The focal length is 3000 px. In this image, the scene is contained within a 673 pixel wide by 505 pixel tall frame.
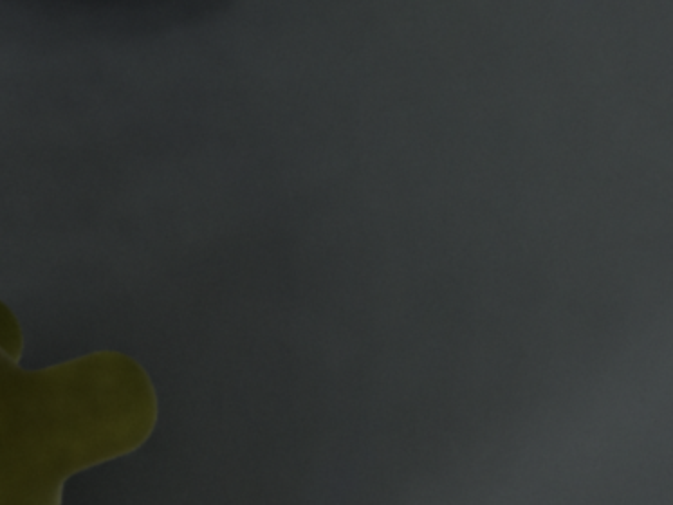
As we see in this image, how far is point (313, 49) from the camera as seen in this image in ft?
1.793

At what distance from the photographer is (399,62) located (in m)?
0.544

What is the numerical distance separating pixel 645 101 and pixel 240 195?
7.6cm

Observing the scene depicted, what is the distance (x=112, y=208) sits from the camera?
1.666 feet

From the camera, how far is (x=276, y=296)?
489mm

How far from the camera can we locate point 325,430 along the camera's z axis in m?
0.463

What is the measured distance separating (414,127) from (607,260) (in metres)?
0.049

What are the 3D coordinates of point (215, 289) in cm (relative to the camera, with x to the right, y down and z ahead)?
(-2.0, 0.6, 49.0)

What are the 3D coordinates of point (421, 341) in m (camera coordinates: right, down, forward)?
(0.014, 0.014, 0.480)

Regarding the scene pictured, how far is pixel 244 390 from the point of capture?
0.470 meters

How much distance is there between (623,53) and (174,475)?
13.8 centimetres

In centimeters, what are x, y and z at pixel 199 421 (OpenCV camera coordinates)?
(-2.1, 2.6, 46.4)

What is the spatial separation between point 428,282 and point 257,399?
4.1 centimetres

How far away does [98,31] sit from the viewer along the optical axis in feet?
1.808

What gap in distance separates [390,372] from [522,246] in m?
0.040

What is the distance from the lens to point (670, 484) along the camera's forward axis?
1.488 ft

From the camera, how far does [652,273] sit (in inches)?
19.48
